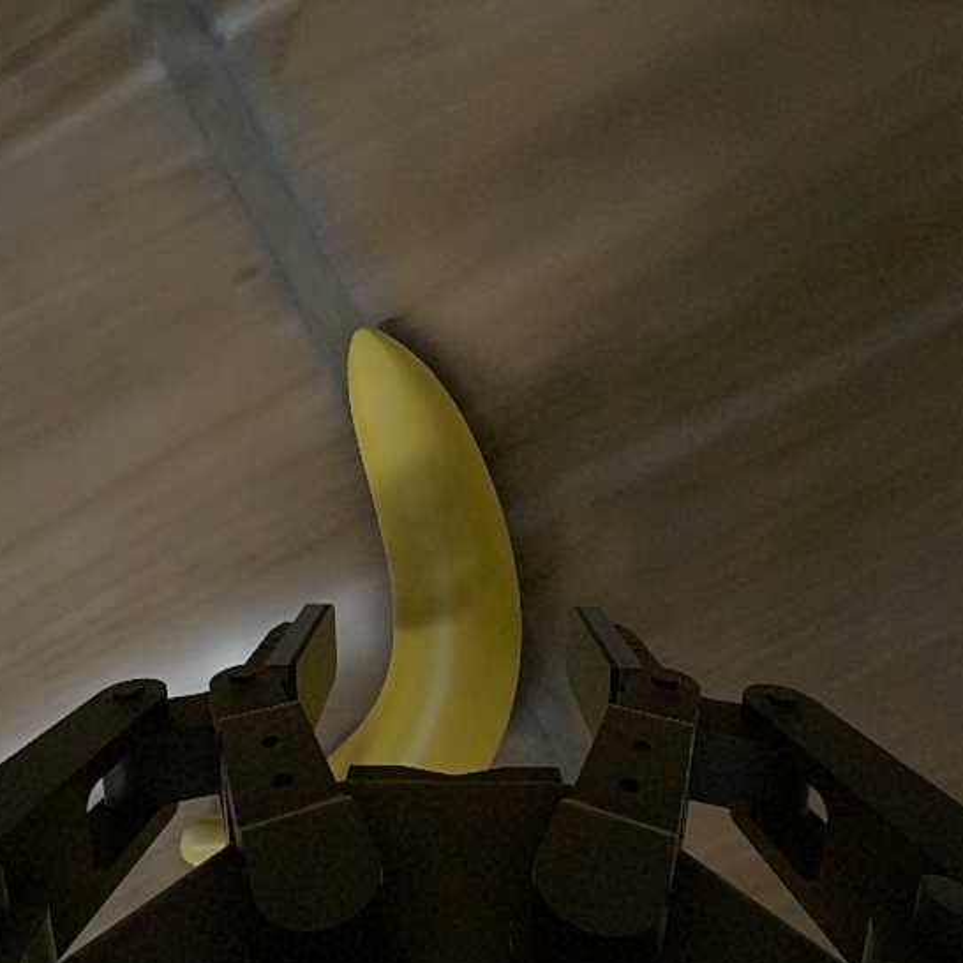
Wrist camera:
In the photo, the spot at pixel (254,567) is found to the left of the gripper.
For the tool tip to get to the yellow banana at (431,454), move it 5 millimetres left, 49 millimetres up and 8 millimetres forward.
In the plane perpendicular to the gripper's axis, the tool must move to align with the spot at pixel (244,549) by 66 millimetres left and 15 millimetres up.
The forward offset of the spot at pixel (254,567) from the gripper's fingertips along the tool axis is 34 millimetres.
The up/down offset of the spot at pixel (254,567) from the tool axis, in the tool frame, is 9 millimetres up.
